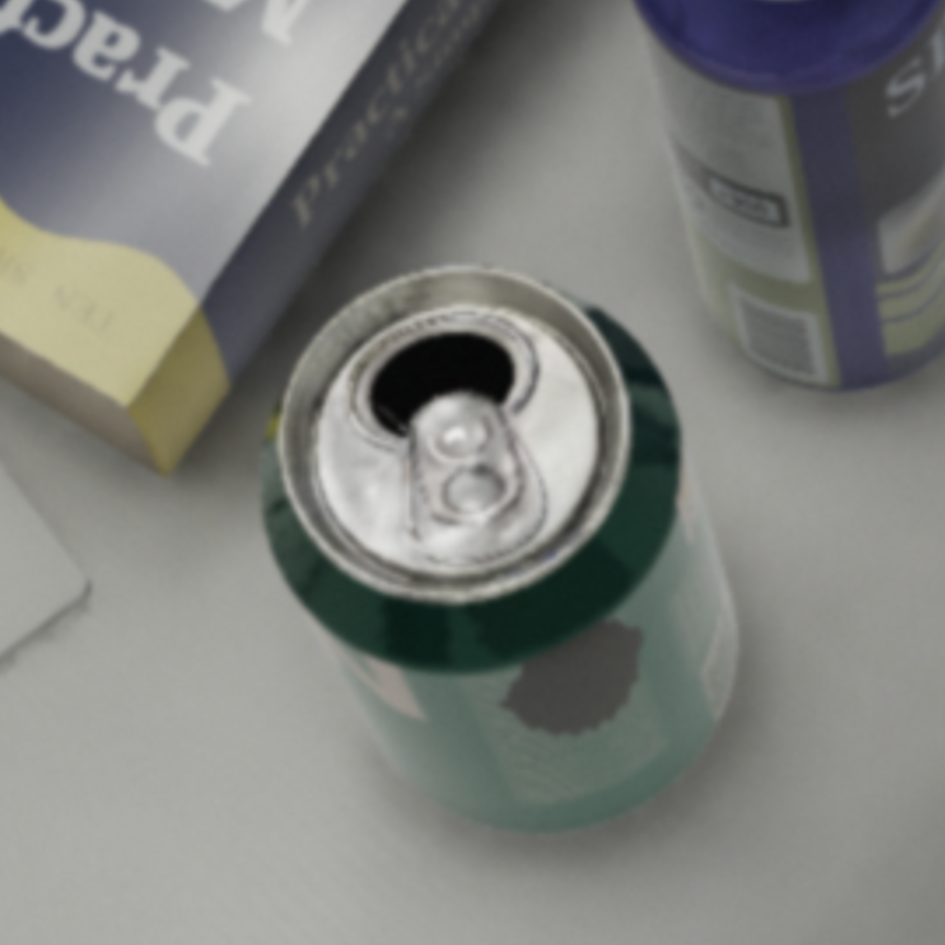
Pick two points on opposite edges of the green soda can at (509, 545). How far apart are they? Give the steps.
Real size ≈ 6.3 cm
Edges: (319, 641), (689, 455)
Size in the image = sqrt((689 - 319)^2 + (641 - 455)^2) = 414 px
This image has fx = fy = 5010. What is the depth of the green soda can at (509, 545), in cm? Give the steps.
Distance = focal length * real size / size in the image = 5010 * 6.3 / 414 = 76.2 cm
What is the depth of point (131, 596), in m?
0.88
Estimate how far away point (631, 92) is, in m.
0.90
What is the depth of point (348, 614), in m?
0.76
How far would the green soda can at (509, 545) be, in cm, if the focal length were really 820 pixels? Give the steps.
Distance = focal length * real size / size in the image = 820 * 6.3 / 414 = 12.5 cm
